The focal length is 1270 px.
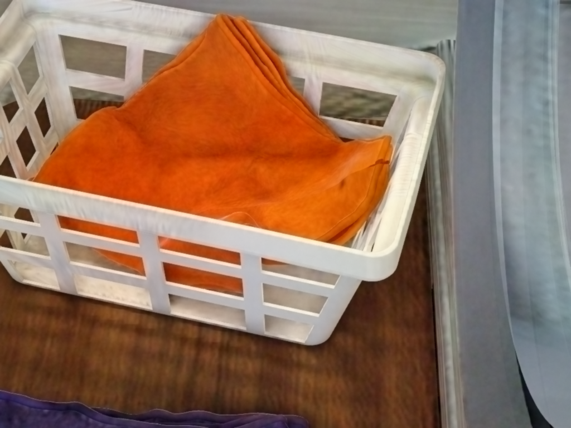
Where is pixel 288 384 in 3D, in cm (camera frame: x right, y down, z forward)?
(0.1, 5.4, 39.8)

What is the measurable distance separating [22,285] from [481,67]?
0.191m

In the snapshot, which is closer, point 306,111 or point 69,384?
point 69,384

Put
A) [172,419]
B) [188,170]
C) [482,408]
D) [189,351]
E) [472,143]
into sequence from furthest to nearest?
1. [188,170]
2. [189,351]
3. [172,419]
4. [472,143]
5. [482,408]

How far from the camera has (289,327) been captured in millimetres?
414

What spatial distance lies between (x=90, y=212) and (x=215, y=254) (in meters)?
0.051

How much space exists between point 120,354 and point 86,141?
0.077 meters

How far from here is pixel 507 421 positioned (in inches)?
9.62

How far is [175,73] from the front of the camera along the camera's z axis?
42.2 cm

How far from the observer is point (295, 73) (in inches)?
16.95

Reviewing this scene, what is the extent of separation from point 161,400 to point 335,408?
0.054m

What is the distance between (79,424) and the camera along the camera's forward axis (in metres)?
0.365

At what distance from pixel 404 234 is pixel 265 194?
7.8 centimetres

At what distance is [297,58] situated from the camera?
43.2cm

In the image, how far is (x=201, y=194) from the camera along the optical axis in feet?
1.417

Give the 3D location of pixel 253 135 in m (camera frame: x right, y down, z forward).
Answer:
(-0.011, -0.026, 0.429)

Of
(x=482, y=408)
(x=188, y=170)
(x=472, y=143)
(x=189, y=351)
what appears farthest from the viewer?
(x=188, y=170)

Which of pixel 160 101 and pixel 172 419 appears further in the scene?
pixel 160 101

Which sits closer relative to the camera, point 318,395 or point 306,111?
point 318,395

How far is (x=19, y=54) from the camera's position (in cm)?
43.0

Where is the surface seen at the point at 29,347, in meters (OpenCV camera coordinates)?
(-0.082, 0.043, 0.404)

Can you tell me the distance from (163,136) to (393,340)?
10.5cm

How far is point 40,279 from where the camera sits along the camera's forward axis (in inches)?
16.69
